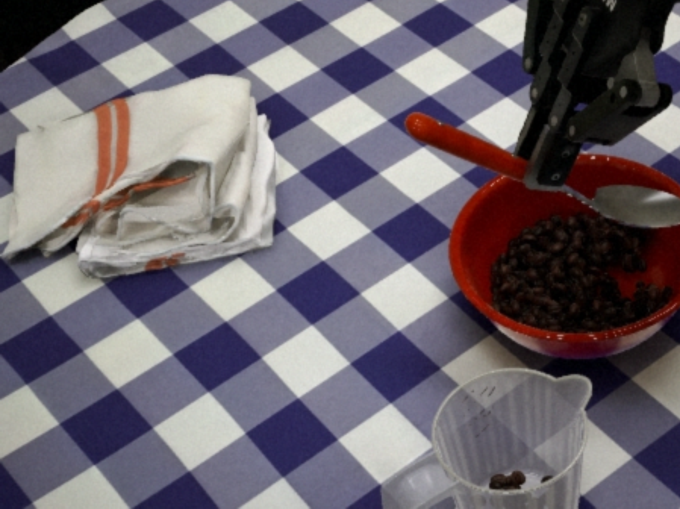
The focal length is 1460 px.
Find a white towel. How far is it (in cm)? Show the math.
Position in the image: (187, 137)
Opposite edges: (12, 205), (276, 154)
Span in pixels = sqrt((276 - 12)^2 + (205 - 154)^2) = 269 px
Physical span: about 19.0 cm
Distance from the camera = focal length * physical span / span in pixels = 1460 * 19.0 / 269 = 103.1 cm
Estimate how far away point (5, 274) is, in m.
1.009
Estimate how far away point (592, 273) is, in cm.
95.4
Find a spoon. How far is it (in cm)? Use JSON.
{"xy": [674, 212], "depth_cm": 82.5}
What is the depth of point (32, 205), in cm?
103.6
